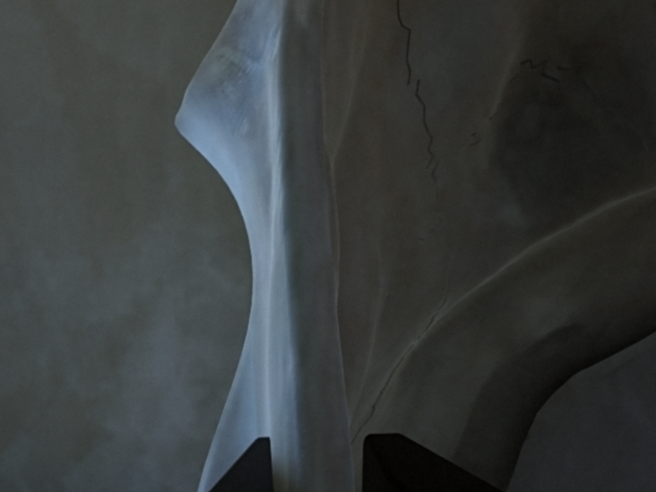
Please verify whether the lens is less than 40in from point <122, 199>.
Yes
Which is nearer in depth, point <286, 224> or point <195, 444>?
Between point <286, 224> and point <195, 444>, the one that comes first in depth is point <286, 224>.
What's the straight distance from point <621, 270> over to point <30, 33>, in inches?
The straight-line distance between point <621, 270> and point <30, 33> is 11.0in.
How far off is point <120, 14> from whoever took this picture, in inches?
Point <120, 14> sits 16.5in from the camera.
